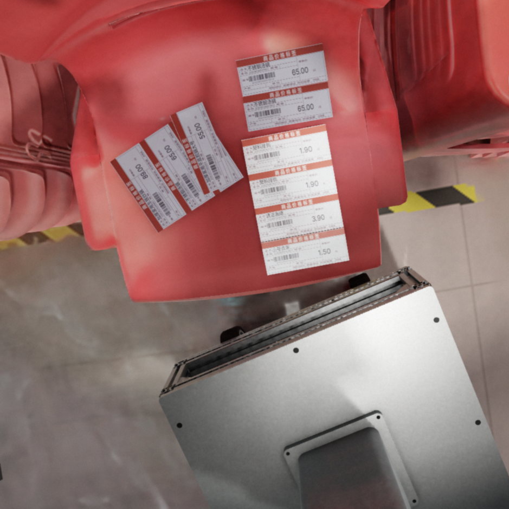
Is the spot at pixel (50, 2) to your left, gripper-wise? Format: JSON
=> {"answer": true}
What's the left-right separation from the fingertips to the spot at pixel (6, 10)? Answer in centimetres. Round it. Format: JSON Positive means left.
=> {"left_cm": 19}
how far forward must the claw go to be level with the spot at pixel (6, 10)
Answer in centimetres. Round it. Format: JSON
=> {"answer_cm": 33}
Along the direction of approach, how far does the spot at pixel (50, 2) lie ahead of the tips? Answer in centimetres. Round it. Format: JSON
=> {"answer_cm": 37}
